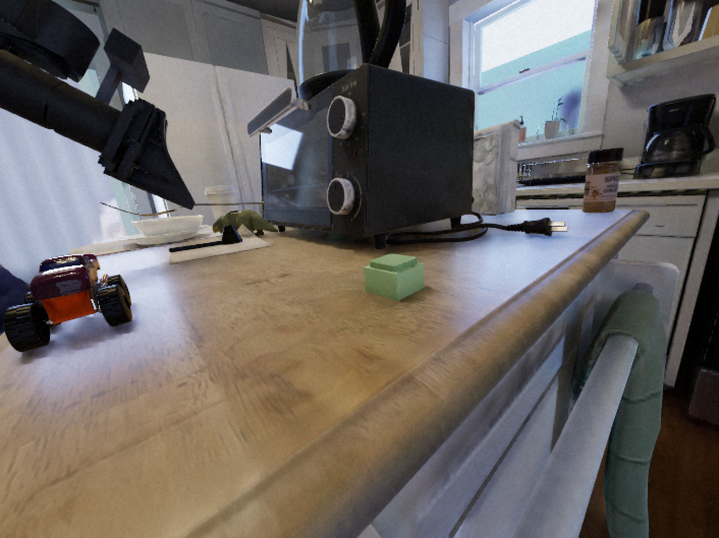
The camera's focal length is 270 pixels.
Input: Depth-wise, pixel (591, 356) or the spice jar @ (608, 174): which comes first?
Output: pixel (591, 356)
Input: Order the dish rack @ (544, 169) and pixel (451, 494) by distance to the camera: which is closest?
Output: pixel (451, 494)
Input: The toy car @ (55, 278) closer than the napkin @ (191, 255)? Reply YES or NO.
Output: YES
Input: The coffee maker @ (664, 116) — depth?
Output: around 1.17m
Input: Out of pixel (679, 226) and pixel (563, 343), which one is the farther away?
Output: pixel (679, 226)
Input: I want to know how far the toaster oven @ (402, 129) is from the camera.
Output: around 0.32m
